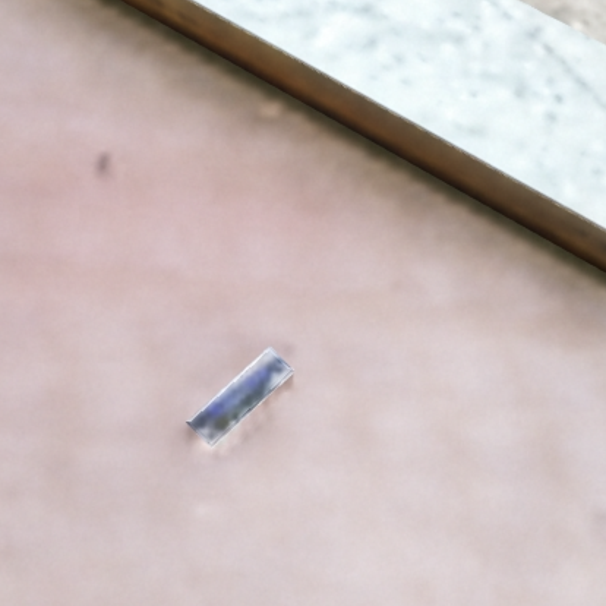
The image puts the small rectangular chip at (253, 375) at a depth of 138 millimeters.
The image puts pixel (368, 407) at a depth of 138 millimeters.
Measured from the camera, the farther of pixel (289, 117) and pixel (555, 596) is pixel (289, 117).
The depth of pixel (438, 577) is 127 millimeters.
Straight-line distance, the small rectangular chip at (253, 375) to pixel (555, 596): 69 millimeters.
Along the camera's viewing axis, pixel (461, 488) is 132 millimeters out.
The camera's distance to pixel (517, 356) comes out to 141 millimeters.
